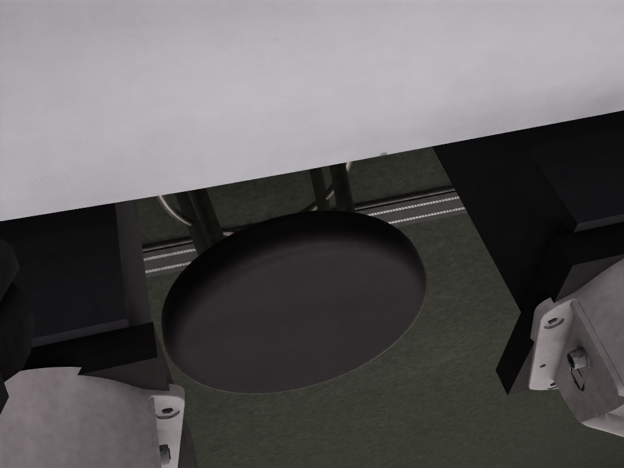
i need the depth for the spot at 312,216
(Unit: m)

Its depth is about 0.744 metres.

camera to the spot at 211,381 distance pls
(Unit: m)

0.882 metres from the camera.

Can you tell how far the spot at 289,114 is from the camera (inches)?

Around 13.3 inches.

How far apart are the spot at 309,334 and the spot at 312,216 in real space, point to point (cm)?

Around 18.5 centimetres.

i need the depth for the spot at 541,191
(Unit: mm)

Estimated at 527 millimetres.

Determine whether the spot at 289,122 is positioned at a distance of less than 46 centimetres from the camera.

Yes.

